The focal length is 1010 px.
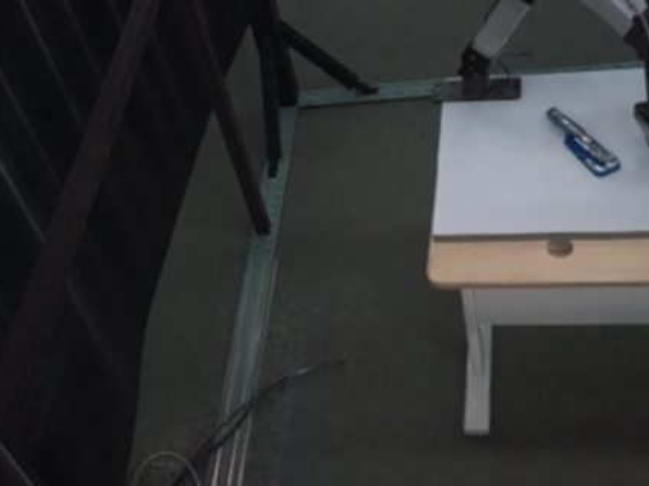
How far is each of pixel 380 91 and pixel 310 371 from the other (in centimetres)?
112.8

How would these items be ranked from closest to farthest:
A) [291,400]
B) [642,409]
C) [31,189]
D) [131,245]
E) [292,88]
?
[31,189] → [642,409] → [291,400] → [131,245] → [292,88]

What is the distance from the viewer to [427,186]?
3.037 meters

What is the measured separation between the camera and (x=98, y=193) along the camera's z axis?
8.463 ft

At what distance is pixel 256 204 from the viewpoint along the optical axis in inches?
114.26

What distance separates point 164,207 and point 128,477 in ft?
2.868

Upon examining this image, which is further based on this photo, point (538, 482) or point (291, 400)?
point (291, 400)

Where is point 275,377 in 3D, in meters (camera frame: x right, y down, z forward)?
(-0.128, 0.355, 2.653)

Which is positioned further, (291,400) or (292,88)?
(292,88)

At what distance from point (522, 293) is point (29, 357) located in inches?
45.44

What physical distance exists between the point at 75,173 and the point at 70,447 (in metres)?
0.757

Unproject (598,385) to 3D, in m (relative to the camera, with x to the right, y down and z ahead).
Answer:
(0.668, 0.347, 2.453)

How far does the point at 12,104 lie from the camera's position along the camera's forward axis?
2.169 m

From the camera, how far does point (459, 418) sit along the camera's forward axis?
96.94 inches

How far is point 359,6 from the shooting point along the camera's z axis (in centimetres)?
375.6

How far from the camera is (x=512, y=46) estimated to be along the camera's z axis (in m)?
3.422

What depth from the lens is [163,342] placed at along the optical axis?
2809 millimetres
